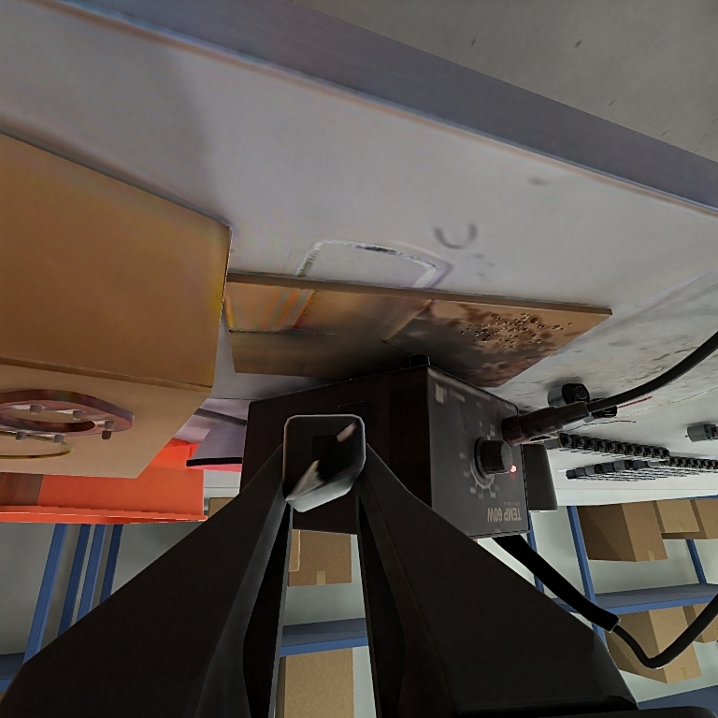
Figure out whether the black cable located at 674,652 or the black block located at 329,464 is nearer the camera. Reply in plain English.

Between the black block located at 329,464 and the black cable located at 674,652, the one closer to the camera is the black block.

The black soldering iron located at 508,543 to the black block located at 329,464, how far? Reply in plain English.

Between the black soldering iron located at 508,543 and the black block located at 329,464, the distance is 27.8 centimetres.

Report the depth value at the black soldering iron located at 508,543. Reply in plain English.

From the viewpoint of this photo, the black soldering iron located at 508,543 is 31.0 centimetres away.

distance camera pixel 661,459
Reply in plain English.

Pixel 661,459 is at a depth of 50.8 centimetres.

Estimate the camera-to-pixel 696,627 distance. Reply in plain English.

In camera coordinates, pixel 696,627 has a depth of 22.1 centimetres.

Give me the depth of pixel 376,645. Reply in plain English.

Measured from the camera, pixel 376,645 is 8.7 centimetres away.

